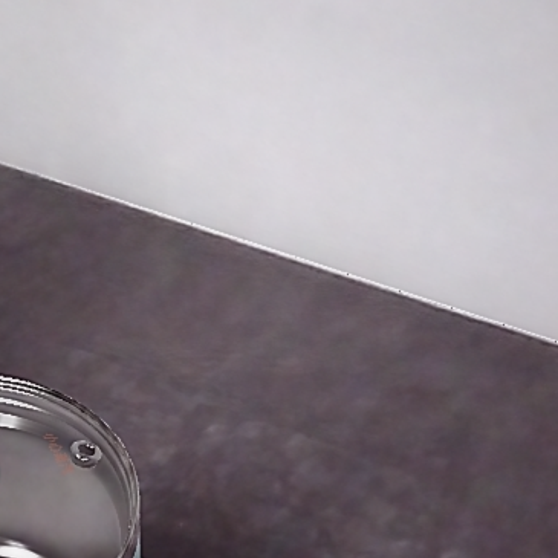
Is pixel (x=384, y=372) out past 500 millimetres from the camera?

Yes.

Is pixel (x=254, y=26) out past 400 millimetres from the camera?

Yes.

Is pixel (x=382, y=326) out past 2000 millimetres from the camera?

No.

